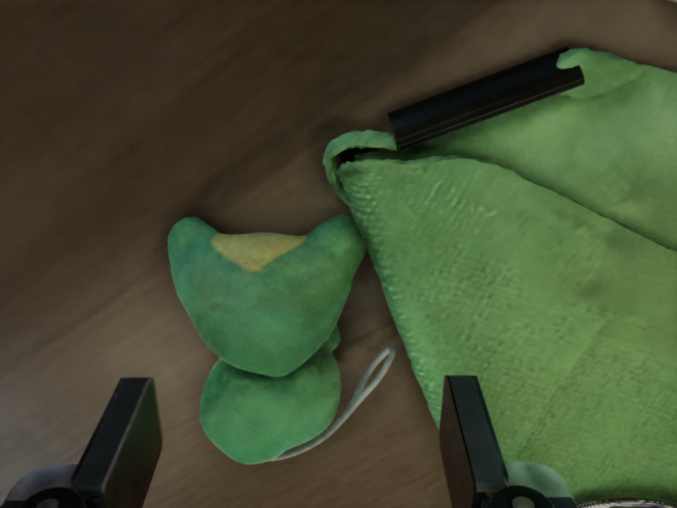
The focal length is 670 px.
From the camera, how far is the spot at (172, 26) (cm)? 16.0 cm, roughly.
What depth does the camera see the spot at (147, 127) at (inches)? Somewhere near 6.7 in.
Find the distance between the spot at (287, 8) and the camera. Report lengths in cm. Somewhere near 15.9 cm.
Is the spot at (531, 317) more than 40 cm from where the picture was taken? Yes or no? No
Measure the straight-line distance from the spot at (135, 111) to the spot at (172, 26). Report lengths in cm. I get 2.3 cm.
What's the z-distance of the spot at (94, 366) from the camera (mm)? Roughly 202 mm.
